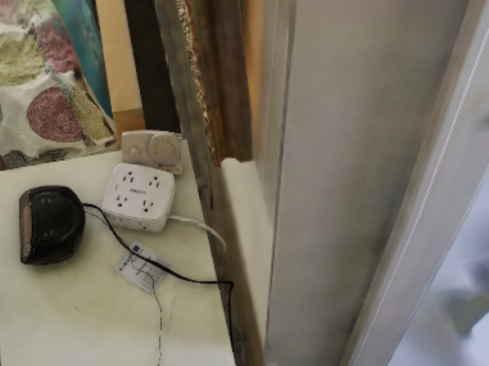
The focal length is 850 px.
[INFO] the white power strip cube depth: 1.4 m
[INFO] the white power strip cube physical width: 0.1 m
